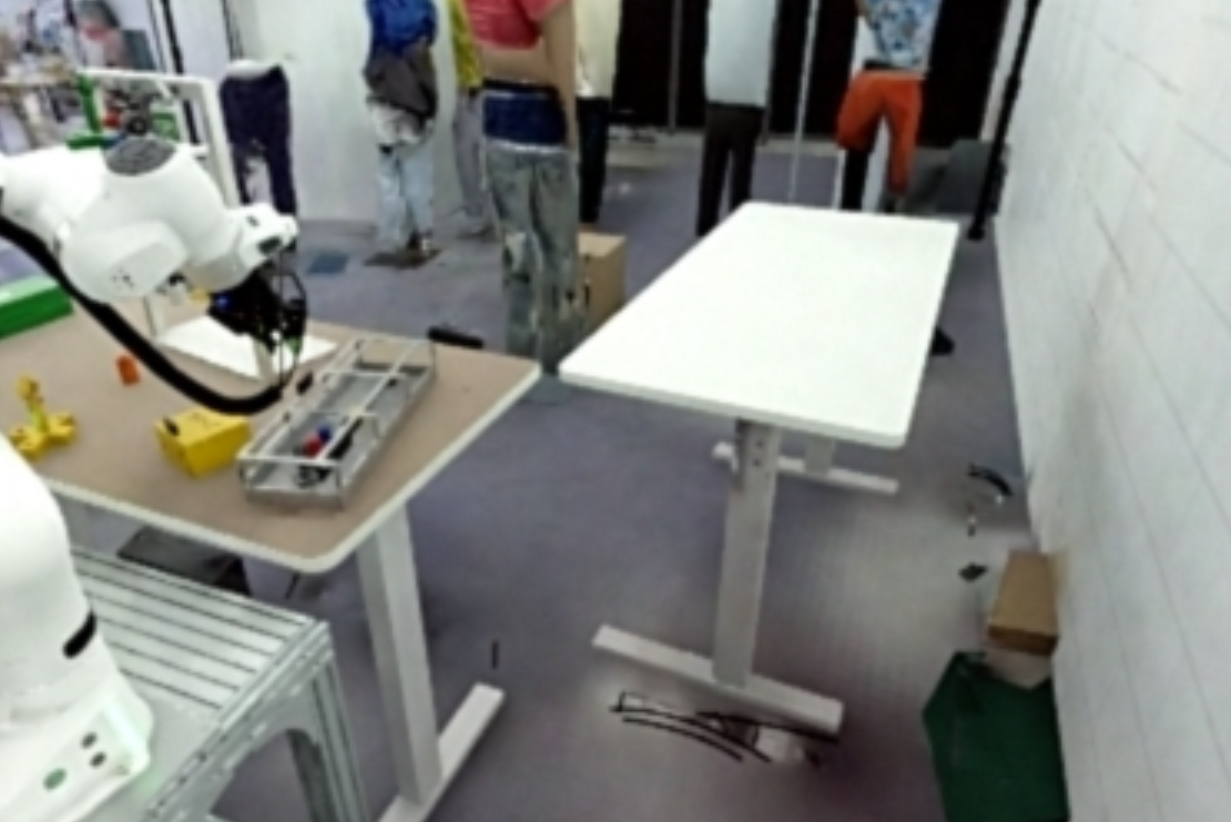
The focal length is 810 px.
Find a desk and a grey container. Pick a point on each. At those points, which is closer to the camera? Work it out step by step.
Desk: pixel (806, 331), depth ~ 166.9 cm
Grey container: pixel (344, 391), depth ~ 132.9 cm
Depths: 132.9 < 166.9
Closer: grey container
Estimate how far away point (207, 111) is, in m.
1.17
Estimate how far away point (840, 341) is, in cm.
162.3
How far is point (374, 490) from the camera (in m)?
1.09
